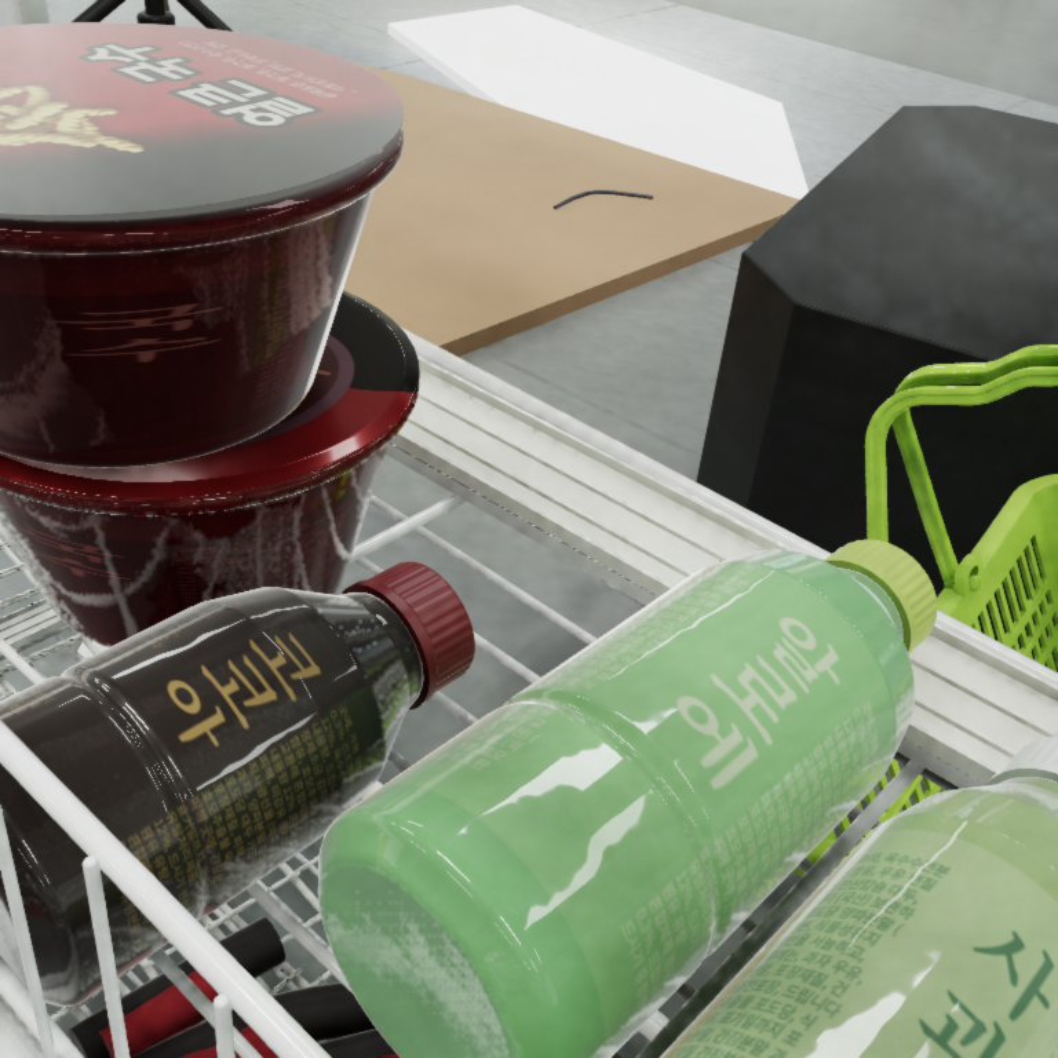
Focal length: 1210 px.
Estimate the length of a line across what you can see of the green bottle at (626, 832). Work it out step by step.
True size ≈ 13.1 cm
Edges: (365, 1011), (904, 643)
Size in pixels = sqrt((904 - 365)^2 + (1011 - 643)^2) = 653 px
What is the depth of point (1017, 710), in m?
0.313
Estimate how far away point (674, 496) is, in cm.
37.7
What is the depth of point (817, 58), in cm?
236.6
